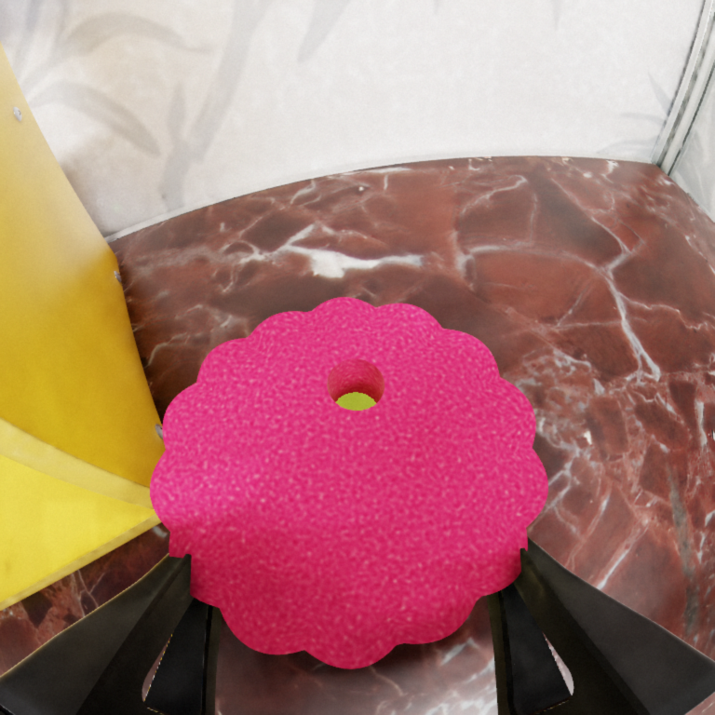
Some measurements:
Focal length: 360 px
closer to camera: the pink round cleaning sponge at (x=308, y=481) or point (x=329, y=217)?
the pink round cleaning sponge at (x=308, y=481)
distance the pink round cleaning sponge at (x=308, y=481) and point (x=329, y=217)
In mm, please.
188 millimeters
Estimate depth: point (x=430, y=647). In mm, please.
103 millimeters
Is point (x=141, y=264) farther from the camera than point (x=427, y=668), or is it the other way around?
point (x=141, y=264)
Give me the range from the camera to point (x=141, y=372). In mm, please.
164 millimeters
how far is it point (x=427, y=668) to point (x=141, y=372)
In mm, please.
191 millimeters
